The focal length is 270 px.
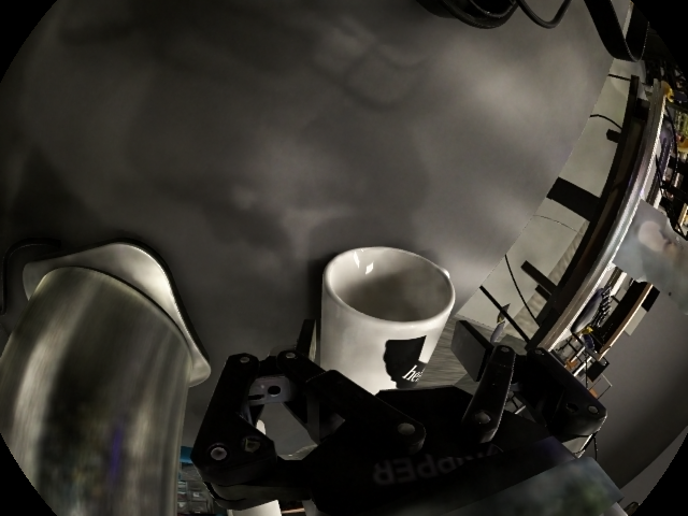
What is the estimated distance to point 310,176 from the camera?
15.8cm

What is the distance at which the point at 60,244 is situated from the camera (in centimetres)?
11.6

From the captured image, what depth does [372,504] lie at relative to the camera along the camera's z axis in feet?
0.14

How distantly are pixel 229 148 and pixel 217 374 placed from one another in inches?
8.47

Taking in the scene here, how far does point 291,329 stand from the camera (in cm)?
22.4

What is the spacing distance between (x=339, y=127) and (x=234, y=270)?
118 mm

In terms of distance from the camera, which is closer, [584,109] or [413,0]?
[413,0]

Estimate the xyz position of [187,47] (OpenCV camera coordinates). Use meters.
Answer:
(-0.084, -0.113, 0.094)

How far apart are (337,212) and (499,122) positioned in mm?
153

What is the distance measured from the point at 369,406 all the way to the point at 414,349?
8.0 cm

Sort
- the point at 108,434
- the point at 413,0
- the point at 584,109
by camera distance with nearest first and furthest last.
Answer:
1. the point at 108,434
2. the point at 413,0
3. the point at 584,109

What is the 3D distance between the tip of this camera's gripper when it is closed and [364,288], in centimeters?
5.8

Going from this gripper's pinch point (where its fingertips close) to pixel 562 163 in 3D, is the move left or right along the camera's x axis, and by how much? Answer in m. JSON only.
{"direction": "right", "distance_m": 0.222}

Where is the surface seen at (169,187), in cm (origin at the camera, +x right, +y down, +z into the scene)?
(-10.5, -4.3, 13.3)

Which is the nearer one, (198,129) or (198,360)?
(198,129)

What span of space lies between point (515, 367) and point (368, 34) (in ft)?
0.64

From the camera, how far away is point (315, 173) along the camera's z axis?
158 millimetres

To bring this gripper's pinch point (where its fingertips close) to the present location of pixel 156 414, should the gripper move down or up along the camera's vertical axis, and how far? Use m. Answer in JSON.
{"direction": "down", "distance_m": 0.044}

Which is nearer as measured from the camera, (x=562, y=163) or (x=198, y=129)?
(x=198, y=129)

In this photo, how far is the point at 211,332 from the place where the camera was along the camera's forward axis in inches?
7.90

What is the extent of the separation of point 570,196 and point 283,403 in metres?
0.70

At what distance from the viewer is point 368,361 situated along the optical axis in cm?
14.8

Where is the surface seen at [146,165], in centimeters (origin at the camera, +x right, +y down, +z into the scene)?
(-11.7, -5.5, 12.0)

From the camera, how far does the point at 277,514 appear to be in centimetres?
19.7

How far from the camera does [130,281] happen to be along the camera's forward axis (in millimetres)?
137

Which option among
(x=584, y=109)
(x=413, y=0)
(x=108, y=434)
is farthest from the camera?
(x=584, y=109)

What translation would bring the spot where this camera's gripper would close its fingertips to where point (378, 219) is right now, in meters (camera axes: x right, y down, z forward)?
(0.000, -0.071, 0.025)
